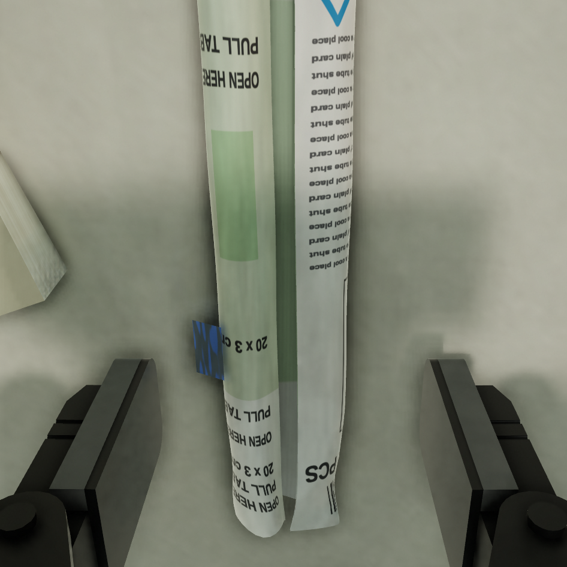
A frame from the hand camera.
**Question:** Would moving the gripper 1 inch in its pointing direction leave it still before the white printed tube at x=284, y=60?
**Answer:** nope

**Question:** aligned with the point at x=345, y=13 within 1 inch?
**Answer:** nope

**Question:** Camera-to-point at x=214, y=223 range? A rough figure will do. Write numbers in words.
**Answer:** five inches

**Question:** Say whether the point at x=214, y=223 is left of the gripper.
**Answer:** yep

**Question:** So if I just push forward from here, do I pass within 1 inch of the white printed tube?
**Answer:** nope

